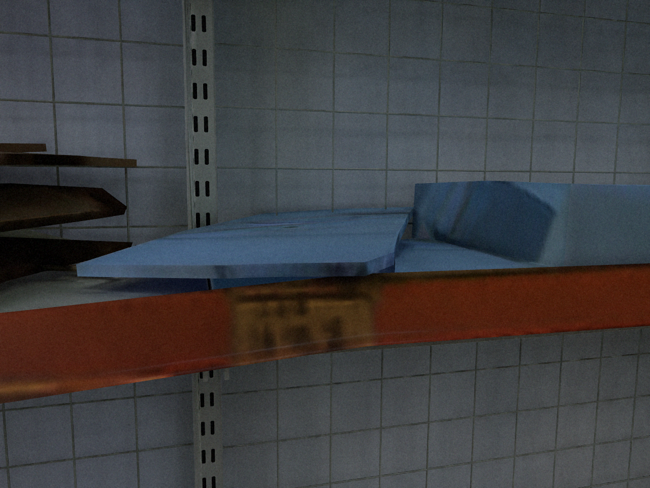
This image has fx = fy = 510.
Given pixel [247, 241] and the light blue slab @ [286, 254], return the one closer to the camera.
the light blue slab @ [286, 254]
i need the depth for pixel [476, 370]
about 0.688m
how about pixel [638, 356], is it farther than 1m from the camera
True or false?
false
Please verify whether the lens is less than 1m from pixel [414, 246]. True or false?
true
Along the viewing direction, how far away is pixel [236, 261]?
about 0.316m
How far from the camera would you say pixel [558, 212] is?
about 0.372m
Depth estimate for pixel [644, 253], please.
about 0.380m
